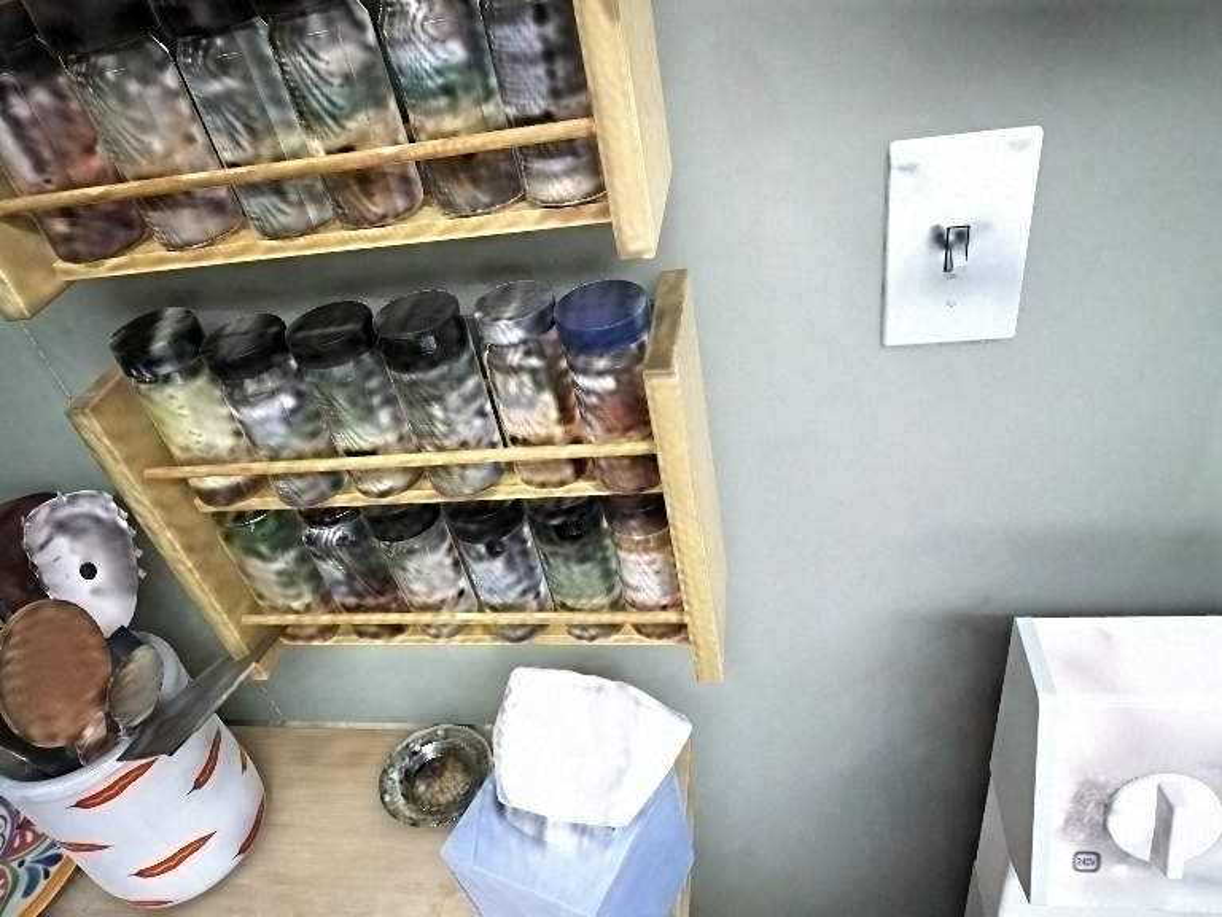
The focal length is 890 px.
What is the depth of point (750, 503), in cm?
57.7
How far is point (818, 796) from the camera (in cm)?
78.7
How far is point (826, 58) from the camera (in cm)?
40.0
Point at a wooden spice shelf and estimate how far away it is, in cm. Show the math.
Position in the image: (167, 524)
Edge pixels: (155, 546), (714, 474)
Apparent size = sqrt((714 - 155)**2 + (546 - 474)**2) = 564 px
True size ~ 33.0 cm
Distance from the camera = focal length * true size / apparent size = 890 * 33.0 / 564 = 52.1 cm
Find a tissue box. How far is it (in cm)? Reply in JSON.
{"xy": [573, 804], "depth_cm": 53.5}
